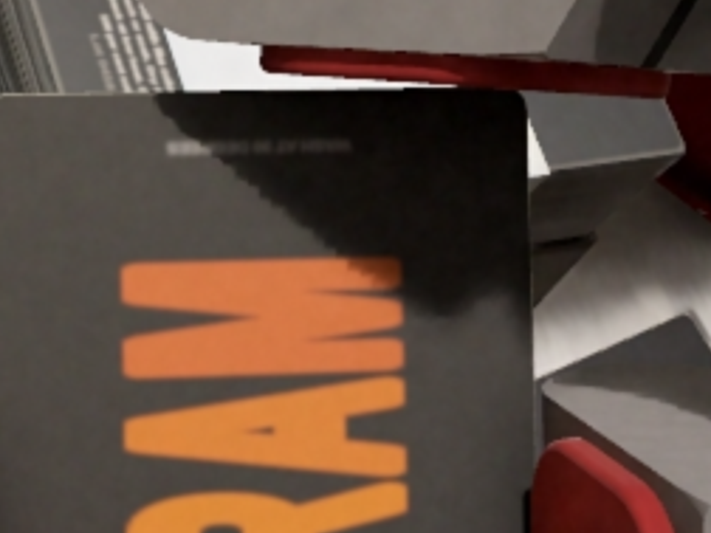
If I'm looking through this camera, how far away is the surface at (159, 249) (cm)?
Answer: 18.7 cm
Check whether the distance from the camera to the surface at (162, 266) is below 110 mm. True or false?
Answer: false
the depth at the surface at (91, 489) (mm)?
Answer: 186 mm
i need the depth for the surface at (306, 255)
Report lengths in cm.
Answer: 18.8 cm
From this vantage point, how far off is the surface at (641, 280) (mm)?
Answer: 593 mm
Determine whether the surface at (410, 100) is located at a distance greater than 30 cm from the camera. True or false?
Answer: false
